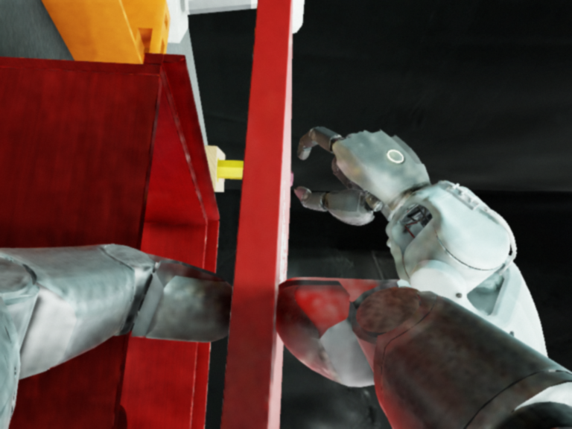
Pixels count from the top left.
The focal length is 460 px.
Looking through the camera, the flat lid at column 266, row 135 is about 9.6 centimeters away.
The camera sees the point at column 184, row 322 at a depth of 8.9 centimeters.
The vector from the flat lid at column 266, row 135 to the point at column 184, row 322 has a length of 4.1 centimeters.
